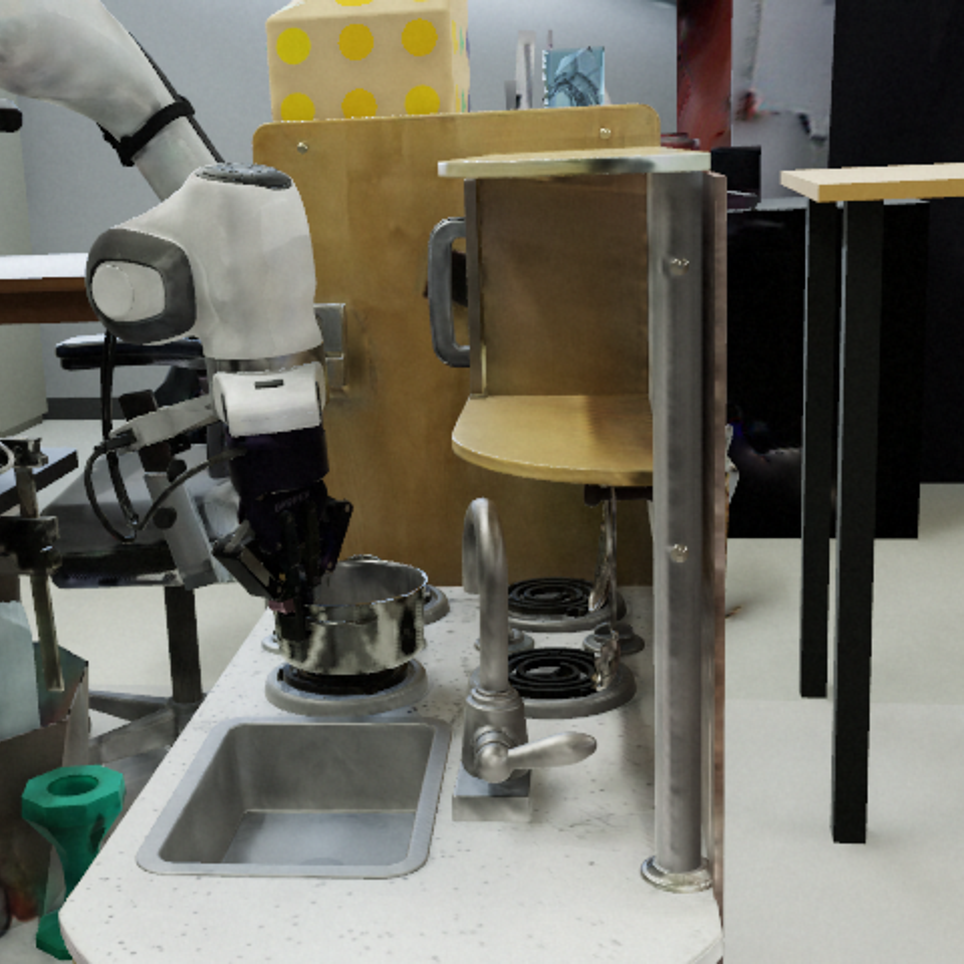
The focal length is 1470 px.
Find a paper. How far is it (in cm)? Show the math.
Position in the image: (17, 655)
Edges: (5, 602), (16, 734)
Span in the image = sqrt((16 - 5)^2 + (734 - 602)^2) = 132 px
True span: about 17.6 cm
Depth = focal length * true span / span in the image = 1470 * 17.6 / 132 = 196.0 cm
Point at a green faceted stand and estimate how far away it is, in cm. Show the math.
Position in the image: (89, 798)
Edges: (22, 800), (100, 841)
Span in the image = sqrt((100 - 22)^2 + (841 - 800)^2) = 88 px
True span: about 11.4 cm
Depth = focal length * true span / span in the image = 1470 * 11.4 / 88 = 190.4 cm
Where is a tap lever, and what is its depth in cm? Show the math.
Position in the image: (529, 756)
Edges: (473, 757), (589, 757)
Span in the image = 589 - 473 = 116 px
True span: about 7.4 cm
Depth = focal length * true span / span in the image = 1470 * 7.4 / 116 = 93.8 cm
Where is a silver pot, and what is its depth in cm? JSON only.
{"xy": [356, 607], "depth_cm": 111.9}
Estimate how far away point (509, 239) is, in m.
1.08
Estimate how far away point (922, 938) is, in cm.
184.4
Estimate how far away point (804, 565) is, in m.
2.59
